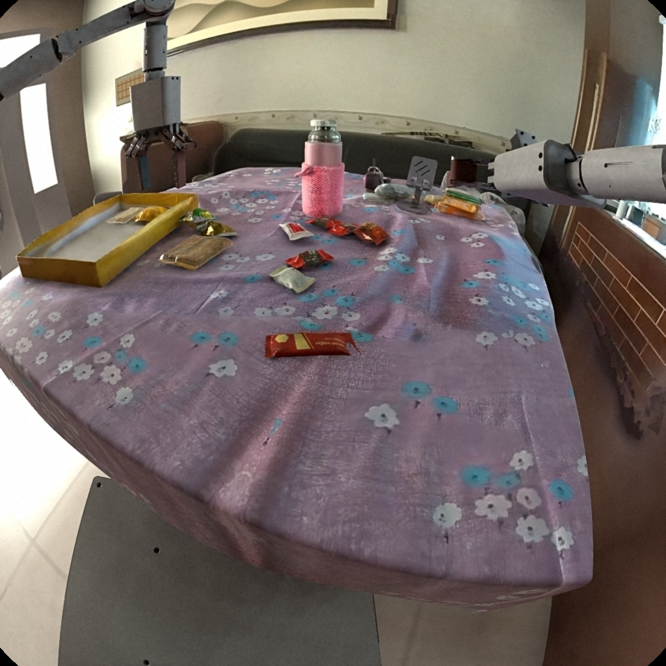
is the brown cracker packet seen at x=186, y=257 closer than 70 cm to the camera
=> yes
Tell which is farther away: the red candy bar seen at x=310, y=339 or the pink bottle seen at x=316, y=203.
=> the pink bottle
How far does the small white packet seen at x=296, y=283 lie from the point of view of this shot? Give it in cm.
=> roughly 36.5 cm
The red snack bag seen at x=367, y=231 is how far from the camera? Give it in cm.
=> roughly 48.3 cm
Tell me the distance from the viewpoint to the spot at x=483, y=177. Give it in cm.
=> roughly 142.4 cm
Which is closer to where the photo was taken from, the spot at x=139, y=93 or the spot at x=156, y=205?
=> the spot at x=139, y=93
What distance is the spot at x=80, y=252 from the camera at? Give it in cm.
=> roughly 42.0 cm
